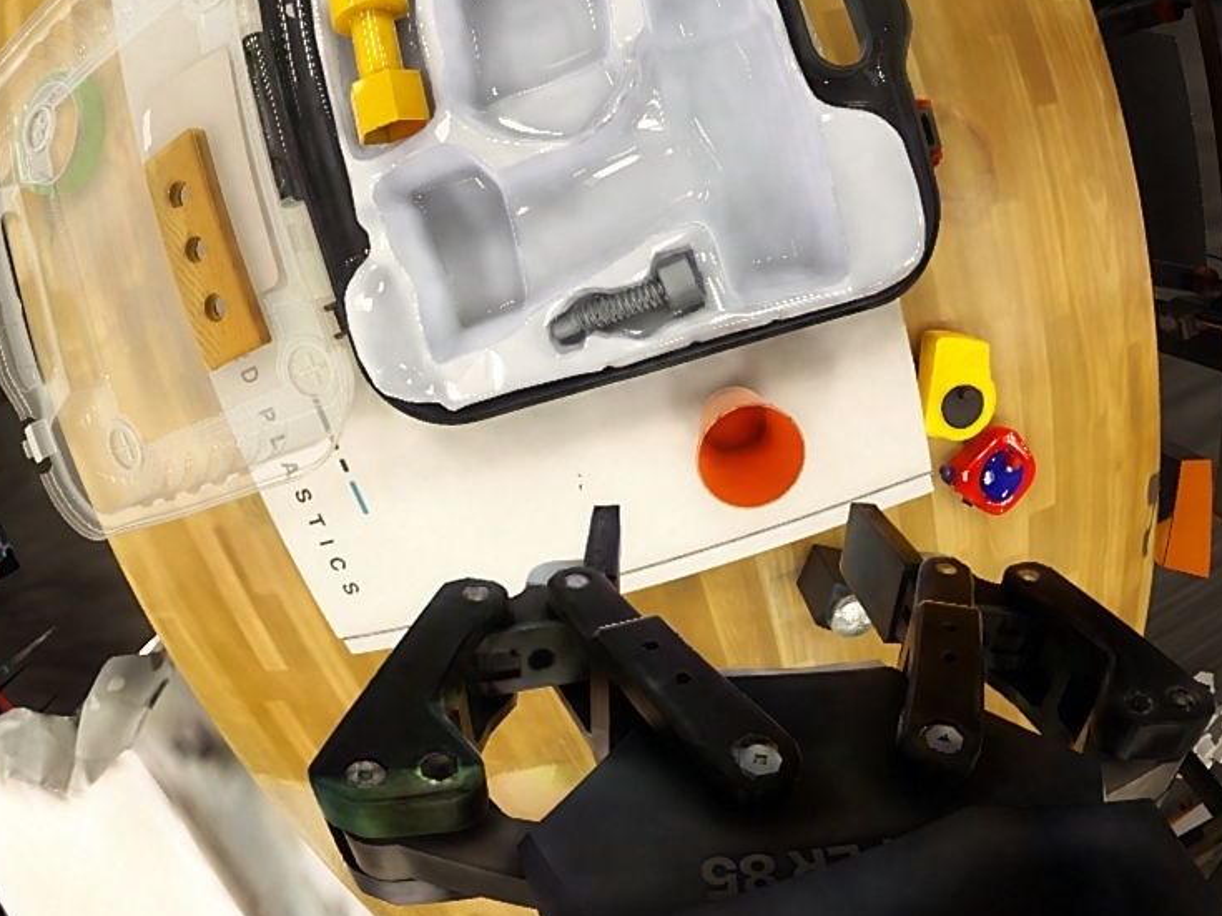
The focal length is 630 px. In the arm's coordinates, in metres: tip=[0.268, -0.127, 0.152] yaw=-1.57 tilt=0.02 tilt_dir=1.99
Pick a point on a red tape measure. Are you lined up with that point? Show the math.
Red tape measure: at (983, 466)
Spot straight below the gripper: (699, 427)
Offset right in the picture: about 0.205 m
Offset up in the picture: about -0.056 m
Picture right, in the arm's axes = (cos(yaw), sin(yaw)) = (cos(-1.57), sin(-1.57)) = (0.001, -1.000)
Picture up, in the arm's axes = (-sin(yaw), cos(yaw)) = (1.000, 0.001)
Move = offset right * picture right + offset up * picture up = 0.205 * (0.001, -1.000) + (-0.056) * (1.000, 0.001) = (-0.056, -0.205) m
New position = tip + move = (0.268, -0.127) + (-0.056, -0.205) = (0.212, -0.332) m
Length of the move = sqrt((-0.056)^2 + (-0.205)^2) = 0.213 m
Lined up (within 0.02 m)? 0.213 >= 0.02, so no
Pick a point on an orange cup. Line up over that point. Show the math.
Orange cup: at (760, 472)
Spot straight below the gripper: (699, 427)
Offset right in the picture: about 0.025 m
Offset up in the picture: about -0.015 m
Picture right, in the arm's axes = (cos(yaw), sin(yaw)) = (cos(-1.57), sin(-1.57)) = (0.001, -1.000)
Picture up, in the arm's axes = (-sin(yaw), cos(yaw)) = (1.000, 0.001)
Move = offset right * picture right + offset up * picture up = 0.025 * (0.001, -1.000) + (-0.015) * (1.000, 0.001) = (-0.015, -0.025) m
New position = tip + move = (0.268, -0.127) + (-0.015, -0.025) = (0.253, -0.152) m
Length of the move = sqrt((-0.015)^2 + (-0.025)^2) = 0.029 m
Already lined up (within 0.02 m)? 0.029 >= 0.02, so no
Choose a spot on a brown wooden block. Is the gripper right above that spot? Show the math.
Brown wooden block: at (185, 165)
Spot straight below the gripper: (699, 427)
Offset right in the picture: about -0.239 m
Offset up in the picture: about 0.123 m
Picture right, in the arm's axes = (cos(yaw), sin(yaw)) = (cos(-1.57), sin(-1.57)) = (0.001, -1.000)
Picture up, in the arm's axes = (-sin(yaw), cos(yaw)) = (1.000, 0.001)
Move = offset right * picture right + offset up * picture up = -0.239 * (0.001, -1.000) + 0.123 * (1.000, 0.001) = (0.123, 0.239) m
New position = tip + move = (0.268, -0.127) + (0.123, 0.239) = (0.391, 0.112) m
Length of the move = sqrt(0.123^2 + 0.239^2) = 0.269 m
Lined up (within 0.02 m)? 0.269 >= 0.02, so no
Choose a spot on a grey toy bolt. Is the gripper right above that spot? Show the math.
Grey toy bolt: at (679, 293)
Spot straight below the gripper: (699, 427)
Offset right in the picture: about -0.013 m
Offset up in the picture: about 0.059 m
Picture right, in the arm's axes = (cos(yaw), sin(yaw)) = (cos(-1.57), sin(-1.57)) = (0.001, -1.000)
Picture up, in the arm's axes = (-sin(yaw), cos(yaw)) = (1.000, 0.001)
Move = offset right * picture right + offset up * picture up = -0.013 * (0.001, -1.000) + 0.059 * (1.000, 0.001) = (0.059, 0.013) m
New position = tip + move = (0.268, -0.127) + (0.059, 0.013) = (0.327, -0.114) m
Length of the move = sqrt(0.059^2 + 0.013^2) = 0.060 m
Lined up (within 0.02 m)? 0.060 >= 0.02, so no
